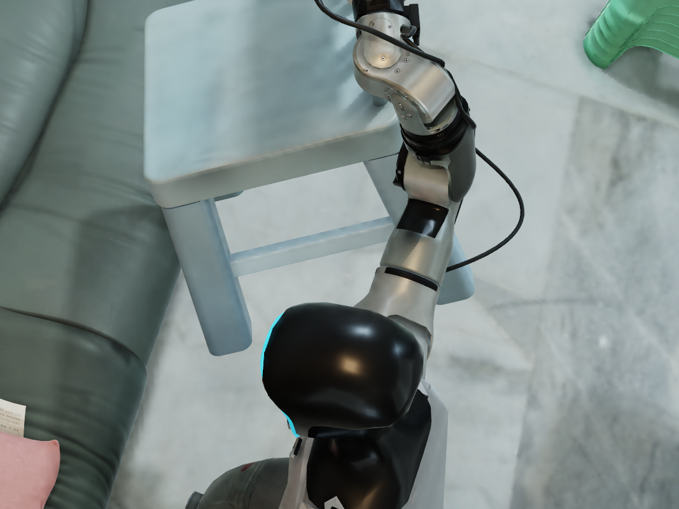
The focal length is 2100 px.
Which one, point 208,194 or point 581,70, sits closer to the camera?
point 208,194

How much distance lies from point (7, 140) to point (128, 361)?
0.336 meters

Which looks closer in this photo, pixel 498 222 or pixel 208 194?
pixel 208 194

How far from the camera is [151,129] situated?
7.778 feet

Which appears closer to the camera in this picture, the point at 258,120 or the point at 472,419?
the point at 258,120

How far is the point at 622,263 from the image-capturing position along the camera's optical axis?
11.030 feet

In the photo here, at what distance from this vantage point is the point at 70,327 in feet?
8.648

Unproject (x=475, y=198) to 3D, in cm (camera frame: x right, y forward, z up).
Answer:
(21.7, 334.7, 9.0)

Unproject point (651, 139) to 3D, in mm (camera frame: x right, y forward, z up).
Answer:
(515, 3463, 191)

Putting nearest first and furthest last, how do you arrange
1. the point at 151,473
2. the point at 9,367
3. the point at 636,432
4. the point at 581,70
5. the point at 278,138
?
1. the point at 278,138
2. the point at 9,367
3. the point at 151,473
4. the point at 636,432
5. the point at 581,70

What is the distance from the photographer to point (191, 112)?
2.372m

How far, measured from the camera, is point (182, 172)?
2309 millimetres

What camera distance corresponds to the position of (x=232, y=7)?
247.9 cm

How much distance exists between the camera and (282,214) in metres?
3.261

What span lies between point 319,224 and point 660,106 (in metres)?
0.640

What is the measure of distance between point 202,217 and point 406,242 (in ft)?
1.137

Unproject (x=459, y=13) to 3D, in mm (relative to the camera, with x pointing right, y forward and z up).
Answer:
(198, 3473, 400)

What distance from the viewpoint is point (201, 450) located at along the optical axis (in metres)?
3.085

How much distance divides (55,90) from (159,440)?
22.95 inches

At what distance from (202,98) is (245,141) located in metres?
0.100

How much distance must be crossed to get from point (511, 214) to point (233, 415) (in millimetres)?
579

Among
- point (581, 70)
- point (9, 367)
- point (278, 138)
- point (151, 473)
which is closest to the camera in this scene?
point (278, 138)

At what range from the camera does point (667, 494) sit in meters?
3.225
